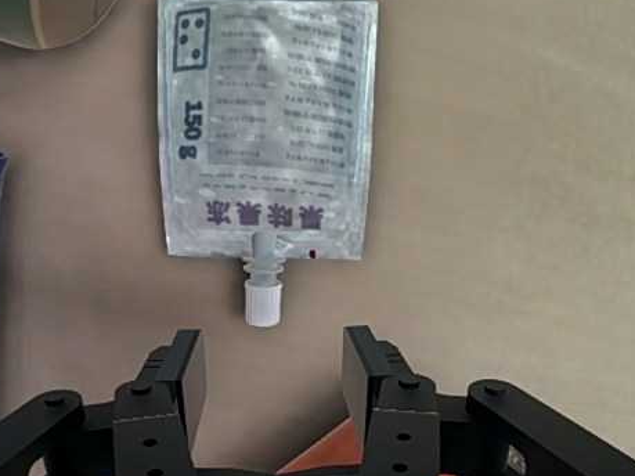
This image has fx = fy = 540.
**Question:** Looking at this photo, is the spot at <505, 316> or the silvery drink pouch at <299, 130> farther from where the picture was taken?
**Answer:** the spot at <505, 316>

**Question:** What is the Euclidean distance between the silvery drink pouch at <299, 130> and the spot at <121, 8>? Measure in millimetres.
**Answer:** 92mm

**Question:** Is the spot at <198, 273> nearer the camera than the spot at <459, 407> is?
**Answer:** no

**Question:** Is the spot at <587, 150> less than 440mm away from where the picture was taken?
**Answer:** yes

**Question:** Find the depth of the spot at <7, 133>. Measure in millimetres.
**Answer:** 201mm

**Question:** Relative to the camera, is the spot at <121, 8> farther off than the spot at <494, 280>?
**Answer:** no

